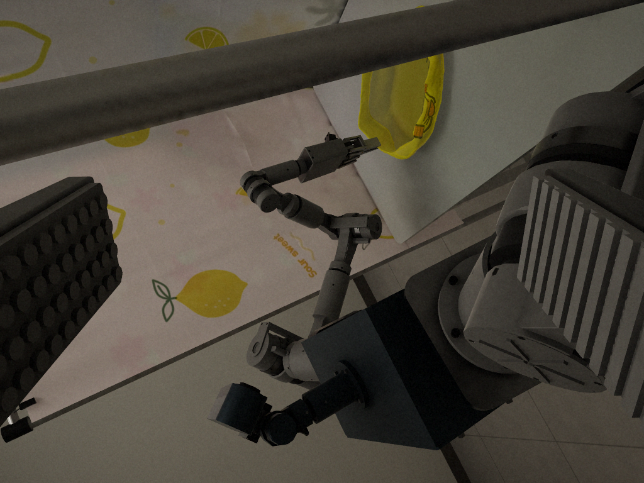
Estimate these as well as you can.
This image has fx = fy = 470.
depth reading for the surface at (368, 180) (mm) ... 1402
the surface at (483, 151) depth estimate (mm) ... 982
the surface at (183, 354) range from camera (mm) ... 1145
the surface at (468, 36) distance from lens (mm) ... 250
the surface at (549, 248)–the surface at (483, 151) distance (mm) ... 966
